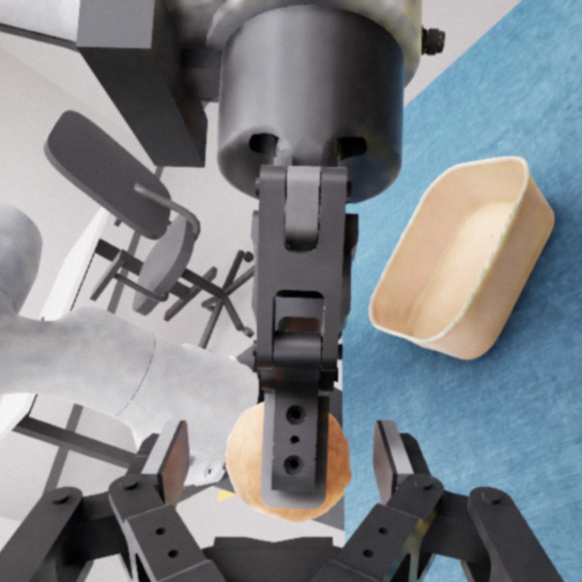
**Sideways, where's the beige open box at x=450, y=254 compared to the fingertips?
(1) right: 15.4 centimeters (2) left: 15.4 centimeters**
1

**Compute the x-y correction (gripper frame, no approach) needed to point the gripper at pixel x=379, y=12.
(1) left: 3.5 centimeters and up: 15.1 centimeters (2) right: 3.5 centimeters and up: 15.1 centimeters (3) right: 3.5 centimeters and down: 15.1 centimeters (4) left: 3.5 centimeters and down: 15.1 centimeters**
2

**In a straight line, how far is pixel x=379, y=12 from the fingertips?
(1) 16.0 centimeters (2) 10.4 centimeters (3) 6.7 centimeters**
1

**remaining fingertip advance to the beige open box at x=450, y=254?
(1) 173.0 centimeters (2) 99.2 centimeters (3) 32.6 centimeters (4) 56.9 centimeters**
3

